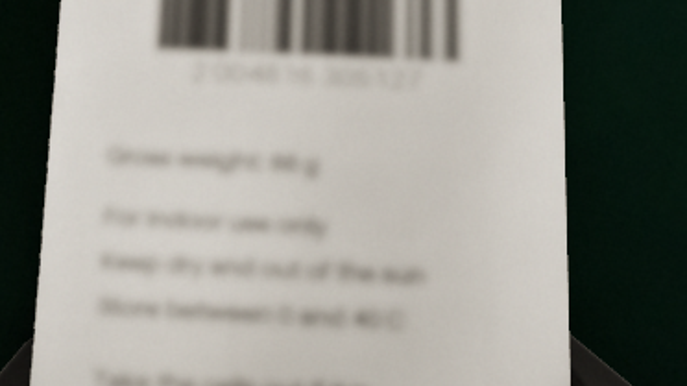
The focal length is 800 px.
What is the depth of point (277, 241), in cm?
9.1
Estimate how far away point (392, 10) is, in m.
0.096
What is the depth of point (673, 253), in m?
0.120
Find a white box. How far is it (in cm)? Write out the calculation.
Position in the image: (252, 161)
Edges: (53, 85), (562, 85)
Span in the image = 562 - 53 = 509 px
Real span: about 6.0 cm
Distance = focal length * real span / span in the image = 800 * 6.0 / 509 = 9.4 cm
